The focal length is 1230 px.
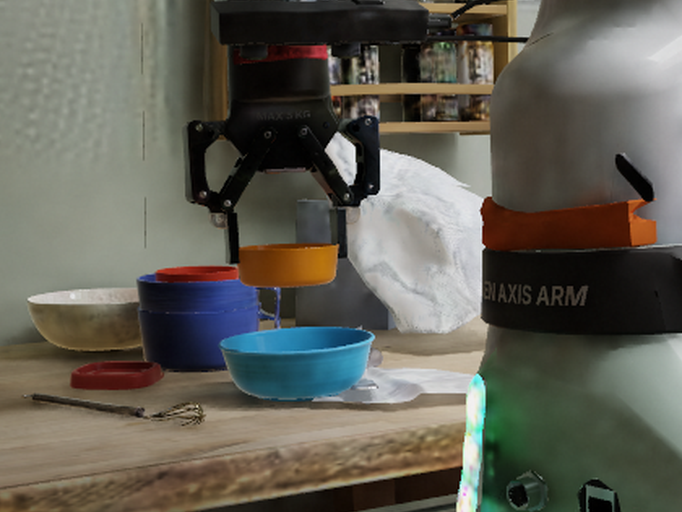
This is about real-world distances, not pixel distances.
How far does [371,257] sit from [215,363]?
214 mm

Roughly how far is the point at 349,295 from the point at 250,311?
237 mm

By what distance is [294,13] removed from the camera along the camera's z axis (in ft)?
2.590

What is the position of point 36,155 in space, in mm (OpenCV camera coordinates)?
(-304, -101, 1217)

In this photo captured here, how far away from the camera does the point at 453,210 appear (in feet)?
3.824

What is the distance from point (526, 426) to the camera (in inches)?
21.57

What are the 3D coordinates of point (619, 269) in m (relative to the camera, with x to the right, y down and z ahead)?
(0.119, 0.006, 0.529)

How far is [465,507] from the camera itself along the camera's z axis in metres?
0.575

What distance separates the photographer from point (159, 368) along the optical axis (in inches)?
39.18

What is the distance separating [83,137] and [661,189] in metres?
0.813

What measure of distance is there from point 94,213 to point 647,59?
0.810 metres

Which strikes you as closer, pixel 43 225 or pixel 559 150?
pixel 559 150

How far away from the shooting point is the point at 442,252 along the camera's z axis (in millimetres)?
1118

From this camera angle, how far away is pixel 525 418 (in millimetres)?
548

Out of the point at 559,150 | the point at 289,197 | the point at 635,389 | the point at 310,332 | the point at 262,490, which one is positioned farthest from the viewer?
the point at 289,197

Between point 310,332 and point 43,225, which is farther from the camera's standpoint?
point 43,225

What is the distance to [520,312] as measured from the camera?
0.557 metres
